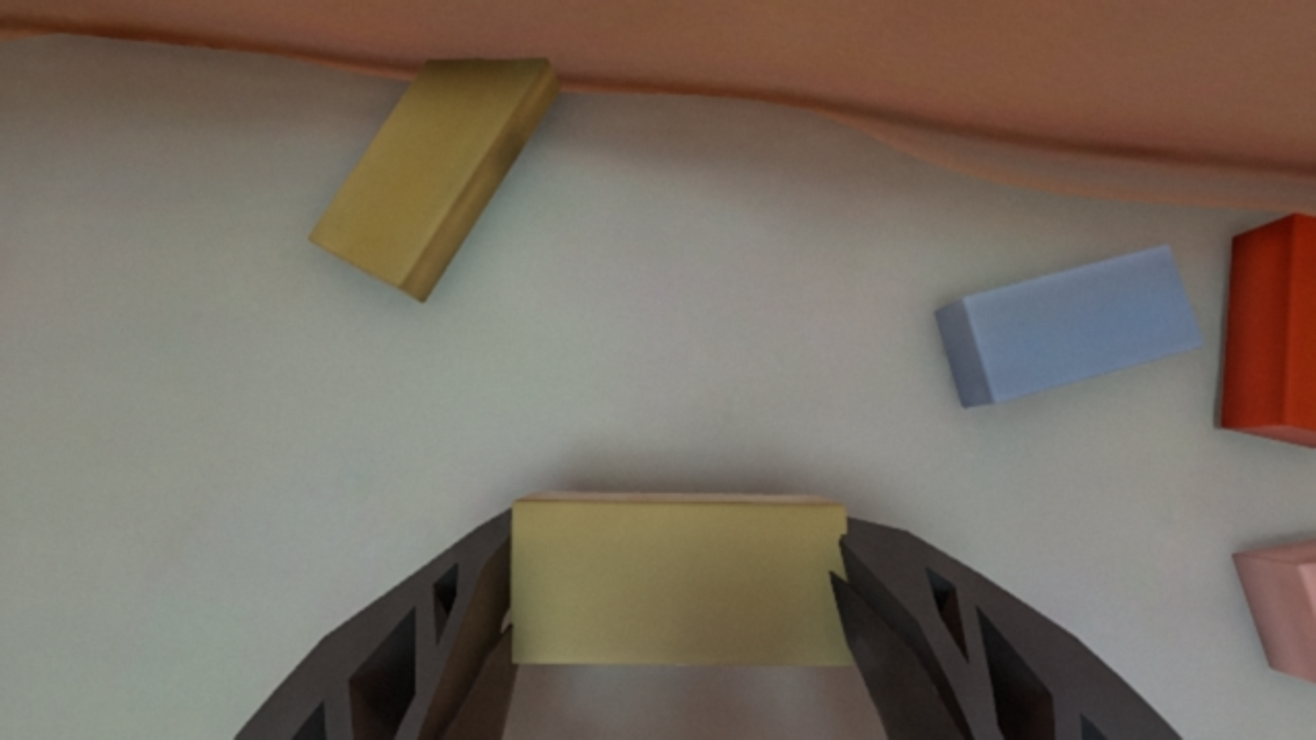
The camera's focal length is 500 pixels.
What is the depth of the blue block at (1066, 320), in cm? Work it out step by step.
Physical size ≈ 2.8 cm
Edges: (1054, 273), (1083, 380)
Apparent size = sqrt((1083 - 1054)^2 + (380 - 273)^2) = 111 px
Depth = focal length * physical size / apparent size = 500 * 2.8 / 111 = 12.6 cm
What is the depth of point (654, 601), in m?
0.084
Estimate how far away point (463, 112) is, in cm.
13.2
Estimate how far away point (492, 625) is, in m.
0.082
